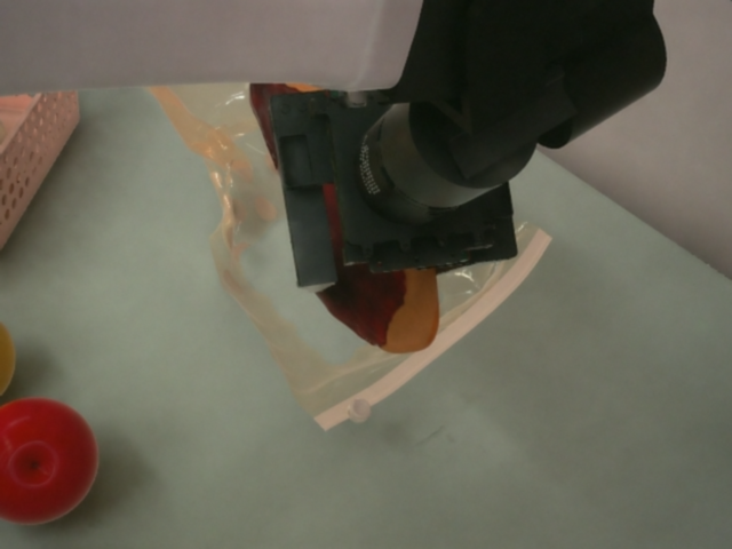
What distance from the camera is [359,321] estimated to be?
553 mm

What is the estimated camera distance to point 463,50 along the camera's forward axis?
33.2 centimetres

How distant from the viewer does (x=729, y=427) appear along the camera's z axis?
696mm

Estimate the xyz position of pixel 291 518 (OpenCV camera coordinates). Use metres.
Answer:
(-0.048, 0.157, 0.619)

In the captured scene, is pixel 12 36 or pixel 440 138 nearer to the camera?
pixel 12 36

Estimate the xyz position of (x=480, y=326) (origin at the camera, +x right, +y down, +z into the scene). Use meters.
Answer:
(0.090, 0.041, 0.757)

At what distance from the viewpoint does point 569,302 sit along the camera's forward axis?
2.567 feet

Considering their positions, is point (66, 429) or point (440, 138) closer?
point (440, 138)

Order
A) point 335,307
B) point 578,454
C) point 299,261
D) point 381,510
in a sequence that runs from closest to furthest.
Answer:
point 299,261, point 335,307, point 381,510, point 578,454

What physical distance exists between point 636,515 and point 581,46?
0.358 m

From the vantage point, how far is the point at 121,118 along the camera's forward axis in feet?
3.081

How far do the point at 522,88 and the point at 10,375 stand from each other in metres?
0.443

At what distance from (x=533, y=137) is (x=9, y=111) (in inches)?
26.86

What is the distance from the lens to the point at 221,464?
64.7 cm

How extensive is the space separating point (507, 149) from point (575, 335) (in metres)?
0.390

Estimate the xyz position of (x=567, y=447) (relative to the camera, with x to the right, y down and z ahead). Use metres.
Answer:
(0.141, 0.121, 0.674)

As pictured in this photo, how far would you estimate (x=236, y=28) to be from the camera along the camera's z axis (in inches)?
11.42

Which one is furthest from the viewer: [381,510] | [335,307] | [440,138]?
[381,510]

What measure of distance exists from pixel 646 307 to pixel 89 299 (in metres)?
0.446

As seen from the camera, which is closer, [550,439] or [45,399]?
[45,399]

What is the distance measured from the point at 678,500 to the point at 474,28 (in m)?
0.433

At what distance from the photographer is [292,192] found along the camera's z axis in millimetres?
503

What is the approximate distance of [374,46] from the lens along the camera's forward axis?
0.315 metres
